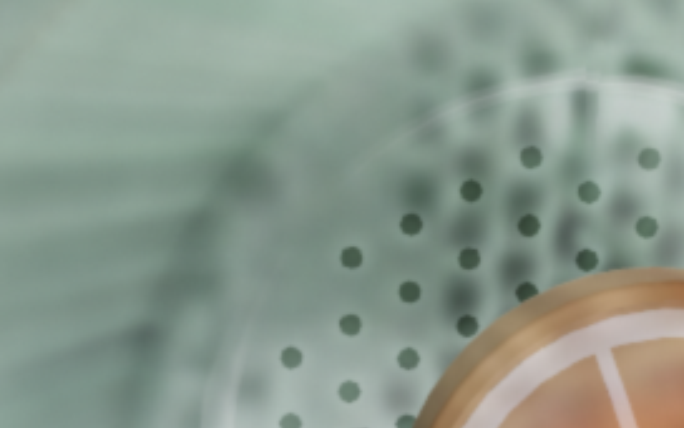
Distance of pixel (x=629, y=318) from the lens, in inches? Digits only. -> 7.0
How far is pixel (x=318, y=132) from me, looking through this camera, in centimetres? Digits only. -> 22.2
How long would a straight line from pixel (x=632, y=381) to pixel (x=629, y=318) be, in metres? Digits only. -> 0.007
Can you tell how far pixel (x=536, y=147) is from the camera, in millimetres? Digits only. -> 226
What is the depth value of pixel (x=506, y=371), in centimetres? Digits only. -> 17.8
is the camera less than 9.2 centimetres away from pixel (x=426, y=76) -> No
